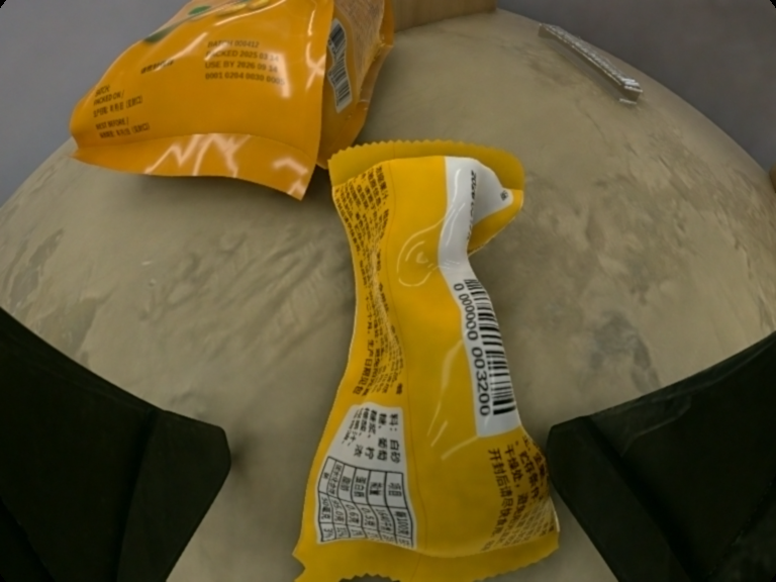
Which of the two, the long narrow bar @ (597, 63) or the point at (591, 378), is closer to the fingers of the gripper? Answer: point at (591, 378)
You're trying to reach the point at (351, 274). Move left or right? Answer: left
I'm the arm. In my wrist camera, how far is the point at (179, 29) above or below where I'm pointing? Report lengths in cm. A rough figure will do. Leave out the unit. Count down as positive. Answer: -13
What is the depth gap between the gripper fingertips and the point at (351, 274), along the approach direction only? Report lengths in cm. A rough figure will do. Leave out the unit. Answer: 4
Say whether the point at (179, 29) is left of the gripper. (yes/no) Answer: yes
